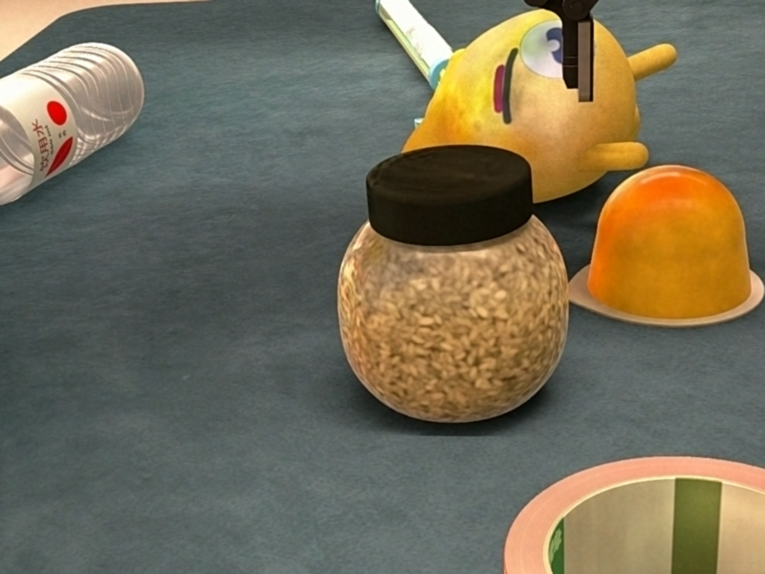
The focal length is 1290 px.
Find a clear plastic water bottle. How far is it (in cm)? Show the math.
Position in the image: (57, 94)
Endpoints: (27, 66), (82, 159)
Size in pixels = √((82 − 27)² + (159 − 66)²) = 108 px
True size ≈ 6.7 cm
Distance = focal length × true size / size in pixels = 1290 × 6.7 / 108 = 80.0 cm
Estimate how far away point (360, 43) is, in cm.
112.5
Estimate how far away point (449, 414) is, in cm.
51.1
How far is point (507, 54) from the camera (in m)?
0.690
